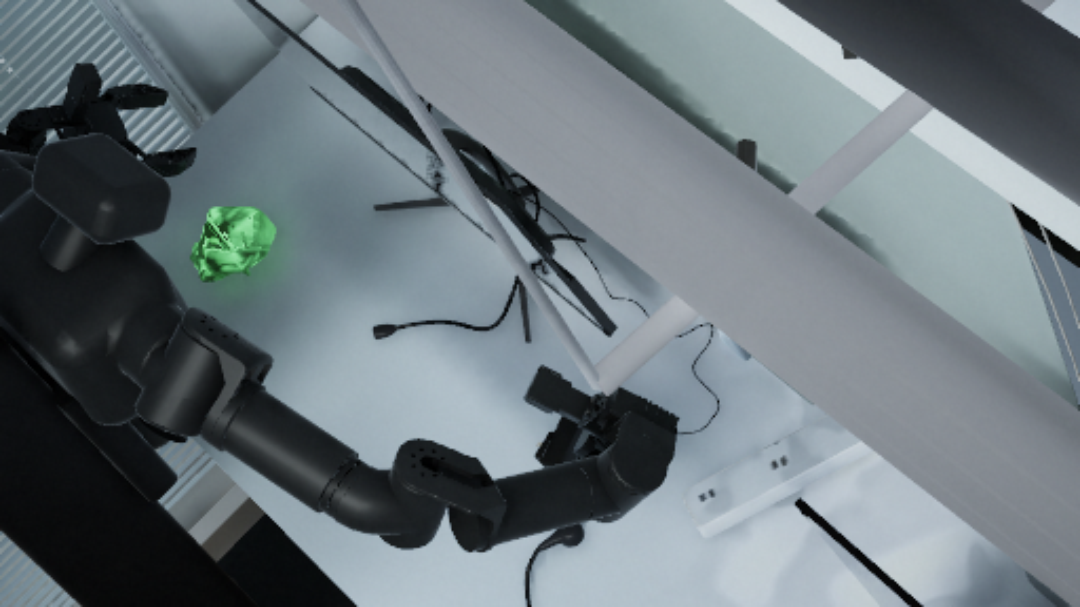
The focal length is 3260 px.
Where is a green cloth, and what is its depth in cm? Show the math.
Position in the image: (241, 239)
Opposite edges: (217, 279), (249, 207)
Size in the image = √((249 - 217)² + (279 - 207)²) = 79 px
Actual size ≈ 11.0 cm
Depth = focal length × actual size / size in the image = 3260 × 11.0 / 79 = 453.9 cm
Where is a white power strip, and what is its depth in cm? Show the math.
Position in the image: (733, 506)
Opposite edges: (763, 448), (787, 495)
Size in the image = √((787 - 763)² + (495 - 448)²) = 53 px
Actual size ≈ 6.6 cm
Depth = focal length × actual size / size in the image = 3260 × 6.6 / 53 = 406.0 cm
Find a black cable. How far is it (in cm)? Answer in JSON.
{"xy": [380, 334], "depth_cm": 440.0}
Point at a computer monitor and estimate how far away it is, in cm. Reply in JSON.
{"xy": [363, 98], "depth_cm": 402.7}
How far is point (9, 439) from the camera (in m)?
3.912
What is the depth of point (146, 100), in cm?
444.8
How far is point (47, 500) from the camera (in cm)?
402.2
